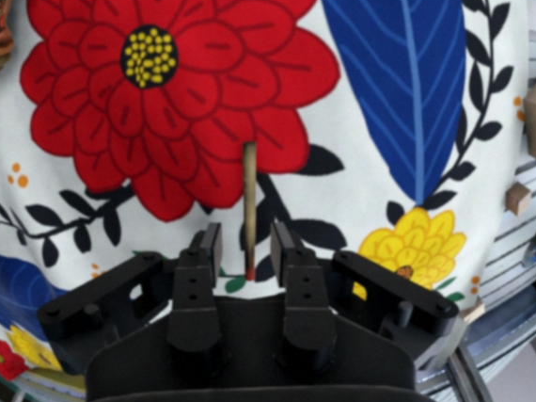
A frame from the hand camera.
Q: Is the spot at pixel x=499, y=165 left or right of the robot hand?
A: right
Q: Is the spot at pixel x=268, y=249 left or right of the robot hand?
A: right
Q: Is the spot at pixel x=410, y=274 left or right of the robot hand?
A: right
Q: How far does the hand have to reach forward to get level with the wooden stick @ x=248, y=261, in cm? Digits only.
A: 2.6
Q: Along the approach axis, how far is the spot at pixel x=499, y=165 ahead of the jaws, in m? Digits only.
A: 0.010
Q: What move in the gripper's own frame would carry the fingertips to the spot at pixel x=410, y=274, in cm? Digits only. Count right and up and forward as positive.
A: (14.2, -5.6, 3.3)
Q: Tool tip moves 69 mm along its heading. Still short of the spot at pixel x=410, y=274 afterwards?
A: No.
